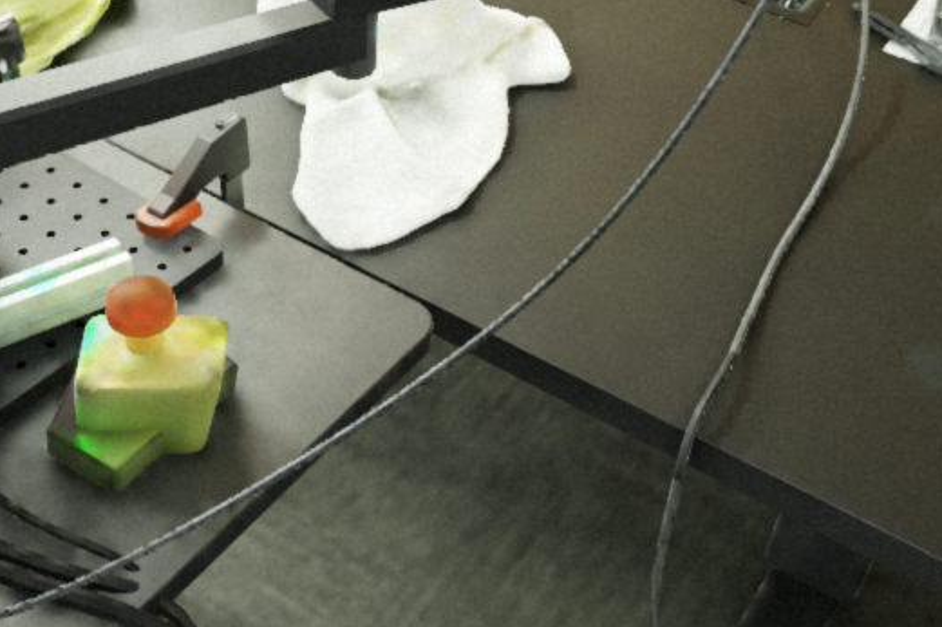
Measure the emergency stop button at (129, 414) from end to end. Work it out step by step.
Actual size ≈ 10.4 cm
Edge pixels: (94, 481), (182, 316)
Apparent size = √((182 - 94)² + (481 - 316)²) = 187 px
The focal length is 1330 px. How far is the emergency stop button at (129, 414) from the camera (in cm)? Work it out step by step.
Distance = focal length × actual size / apparent size = 1330 × 10.4 / 187 = 74.0 cm
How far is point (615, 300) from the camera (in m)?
0.968
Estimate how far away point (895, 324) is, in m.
0.973
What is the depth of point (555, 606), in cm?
163.9
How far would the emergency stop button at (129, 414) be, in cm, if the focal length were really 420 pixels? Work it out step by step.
Distance = focal length × actual size / apparent size = 420 × 10.4 / 187 = 23.4 cm
